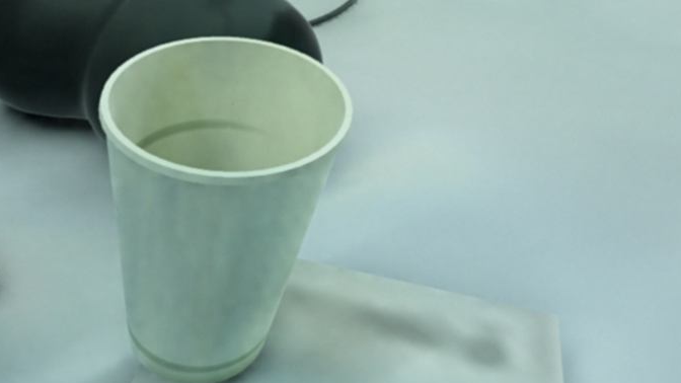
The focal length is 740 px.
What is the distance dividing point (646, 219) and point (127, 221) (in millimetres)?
263

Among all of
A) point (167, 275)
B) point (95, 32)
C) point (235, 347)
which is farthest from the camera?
point (95, 32)

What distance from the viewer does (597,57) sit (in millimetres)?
506

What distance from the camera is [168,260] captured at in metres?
0.184

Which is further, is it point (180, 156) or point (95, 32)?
point (95, 32)

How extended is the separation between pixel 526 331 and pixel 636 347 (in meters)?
0.062

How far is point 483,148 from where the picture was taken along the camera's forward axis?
0.396m

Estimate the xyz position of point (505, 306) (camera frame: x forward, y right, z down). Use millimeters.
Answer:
(265, 57, 40)

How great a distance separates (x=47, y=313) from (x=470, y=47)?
333 mm

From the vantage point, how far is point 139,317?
0.208m

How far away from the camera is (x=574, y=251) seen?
0.334 meters

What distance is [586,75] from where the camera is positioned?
0.481 metres

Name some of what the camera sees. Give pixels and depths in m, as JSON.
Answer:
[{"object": "white paper cup", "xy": [233, 180], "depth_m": 0.164}]

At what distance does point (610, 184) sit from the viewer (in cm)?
38.2

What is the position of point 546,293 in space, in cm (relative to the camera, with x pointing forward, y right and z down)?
(31.0, 8.3, 4.1)

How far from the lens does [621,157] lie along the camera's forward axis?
40.5cm

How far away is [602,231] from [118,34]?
23.3 cm

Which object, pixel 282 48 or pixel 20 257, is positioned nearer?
pixel 282 48
